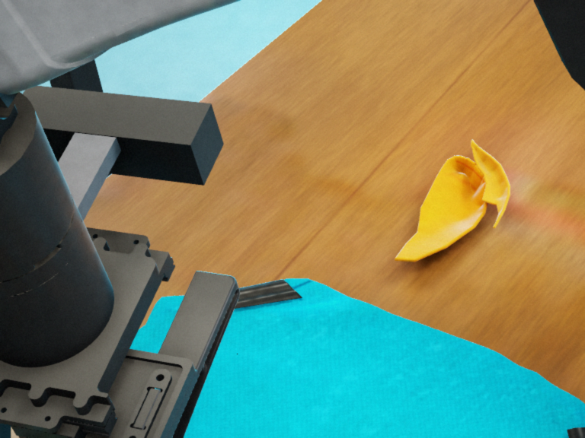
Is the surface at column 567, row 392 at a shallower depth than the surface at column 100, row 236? No.
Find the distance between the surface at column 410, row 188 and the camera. 928 millimeters.
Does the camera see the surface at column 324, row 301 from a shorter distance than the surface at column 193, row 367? No.
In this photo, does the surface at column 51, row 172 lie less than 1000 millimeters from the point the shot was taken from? Yes.
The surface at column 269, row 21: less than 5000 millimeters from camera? Yes.
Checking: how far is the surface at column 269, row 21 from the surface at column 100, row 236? 1923 millimeters.
